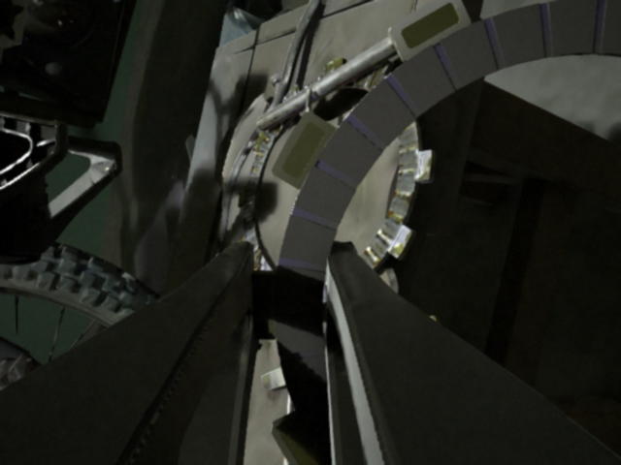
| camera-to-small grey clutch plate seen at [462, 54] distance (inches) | 3.7 |
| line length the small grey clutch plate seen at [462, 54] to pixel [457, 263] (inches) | 21.6 |
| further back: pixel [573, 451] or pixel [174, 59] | pixel [174, 59] |
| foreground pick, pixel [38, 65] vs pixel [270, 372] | pixel [270, 372] |
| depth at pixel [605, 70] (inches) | 20.2 |
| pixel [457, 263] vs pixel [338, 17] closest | pixel [338, 17] |
